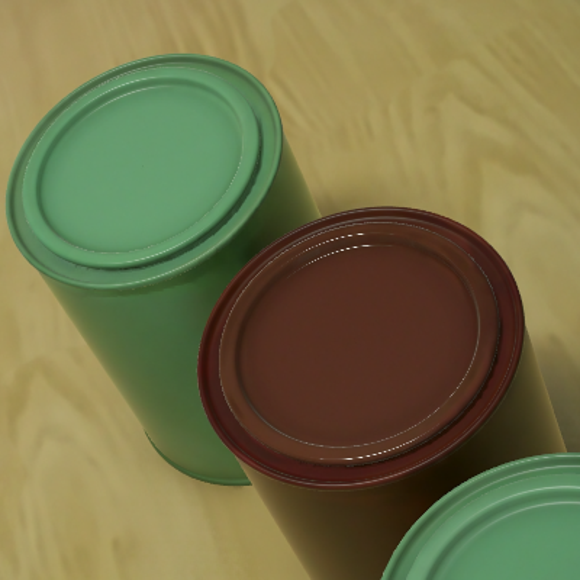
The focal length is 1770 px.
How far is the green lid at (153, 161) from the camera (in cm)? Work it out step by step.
Real size ≈ 8.7 cm
Edges: (29, 224), (253, 112)
Apparent size = √((253 − 29)² + (224 − 112)²) = 250 px
Depth = focal length × real size ÷ apparent size = 1770 × 8.7 ÷ 250 = 61.6 cm
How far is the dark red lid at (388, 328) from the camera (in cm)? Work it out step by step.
Real size ≈ 8.7 cm
Edges: (230, 408), (487, 279)
Apparent size = √((487 − 230)² + (408 − 279)²) = 288 px
Depth = focal length × real size ÷ apparent size = 1770 × 8.7 ÷ 288 = 53.5 cm
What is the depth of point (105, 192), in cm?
61.9
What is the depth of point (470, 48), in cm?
78.4
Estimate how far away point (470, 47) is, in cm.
78.4
